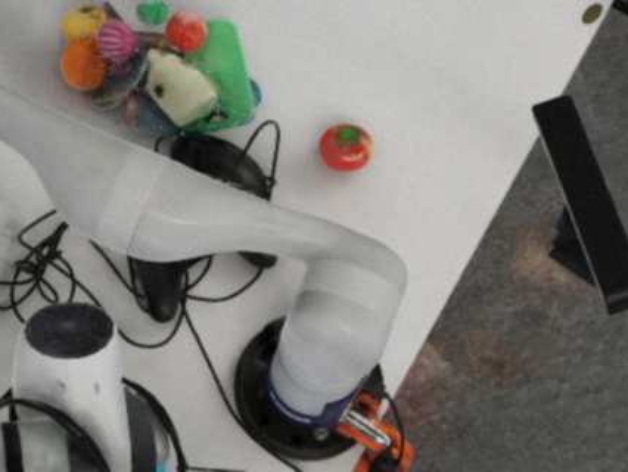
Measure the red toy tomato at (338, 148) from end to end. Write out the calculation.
Real span ~ 6.2 cm
Edges: (318, 148), (372, 148)
Span in the image = 372 - 318 = 54 px
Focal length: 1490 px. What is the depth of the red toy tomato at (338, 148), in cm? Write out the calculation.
Distance = focal length * real span / span in the image = 1490 * 6.2 / 54 = 171.1 cm
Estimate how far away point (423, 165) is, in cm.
174.7
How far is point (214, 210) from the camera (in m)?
1.289
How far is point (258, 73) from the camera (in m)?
1.755
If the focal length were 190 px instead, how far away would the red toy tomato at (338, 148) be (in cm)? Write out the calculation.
Distance = focal length * real span / span in the image = 190 * 6.2 / 54 = 21.8 cm
